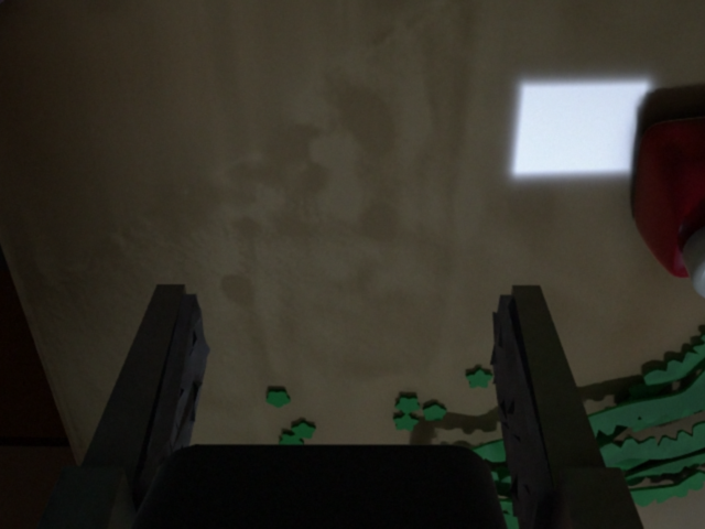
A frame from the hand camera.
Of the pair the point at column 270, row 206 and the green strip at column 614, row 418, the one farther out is the green strip at column 614, row 418.
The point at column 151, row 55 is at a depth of 0.18 m.
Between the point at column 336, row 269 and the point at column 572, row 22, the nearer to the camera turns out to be the point at column 572, row 22.
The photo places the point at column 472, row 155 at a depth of 0.20 m.
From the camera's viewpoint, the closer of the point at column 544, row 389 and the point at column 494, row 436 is the point at column 544, row 389.
